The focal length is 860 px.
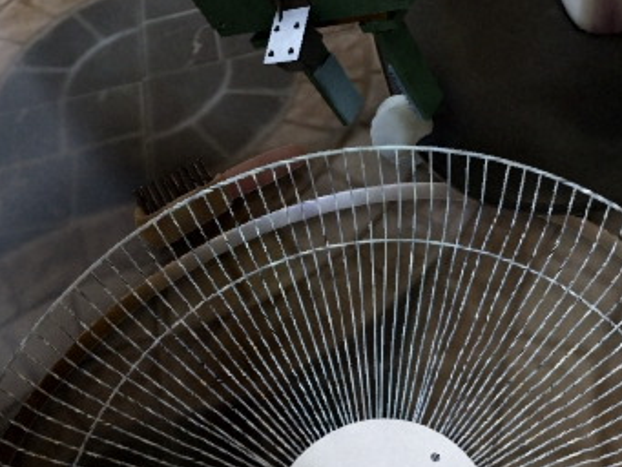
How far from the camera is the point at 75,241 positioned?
0.61 m

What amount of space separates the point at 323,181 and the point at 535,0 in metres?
0.20

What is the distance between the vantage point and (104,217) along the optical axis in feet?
2.02

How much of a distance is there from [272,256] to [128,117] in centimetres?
17.9

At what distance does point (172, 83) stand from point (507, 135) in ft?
0.90

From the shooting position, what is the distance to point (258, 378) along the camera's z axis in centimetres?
52.8

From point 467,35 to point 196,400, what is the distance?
12.04 inches

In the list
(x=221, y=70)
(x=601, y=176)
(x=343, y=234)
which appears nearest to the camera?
(x=601, y=176)

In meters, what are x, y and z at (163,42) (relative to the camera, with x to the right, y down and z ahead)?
(-0.120, -0.155, 0.705)

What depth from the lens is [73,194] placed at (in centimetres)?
63.3

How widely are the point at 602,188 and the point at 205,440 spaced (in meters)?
0.28

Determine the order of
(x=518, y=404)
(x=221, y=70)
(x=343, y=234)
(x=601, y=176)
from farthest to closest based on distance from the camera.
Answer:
(x=221, y=70), (x=343, y=234), (x=601, y=176), (x=518, y=404)

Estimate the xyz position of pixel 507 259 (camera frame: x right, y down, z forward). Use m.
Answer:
(0.121, 0.016, 0.523)

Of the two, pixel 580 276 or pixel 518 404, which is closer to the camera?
pixel 518 404

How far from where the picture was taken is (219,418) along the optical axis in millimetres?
519

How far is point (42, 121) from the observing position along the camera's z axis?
0.68 metres

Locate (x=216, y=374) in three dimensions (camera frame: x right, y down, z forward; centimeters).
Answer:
(-5.6, 8.5, 53.5)

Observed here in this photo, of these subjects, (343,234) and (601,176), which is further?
(343,234)

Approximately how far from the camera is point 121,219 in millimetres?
613

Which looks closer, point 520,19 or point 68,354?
point 68,354

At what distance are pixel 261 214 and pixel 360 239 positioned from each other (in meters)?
0.07

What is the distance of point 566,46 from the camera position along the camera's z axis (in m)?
0.57

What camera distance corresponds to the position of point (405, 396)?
19.84 inches
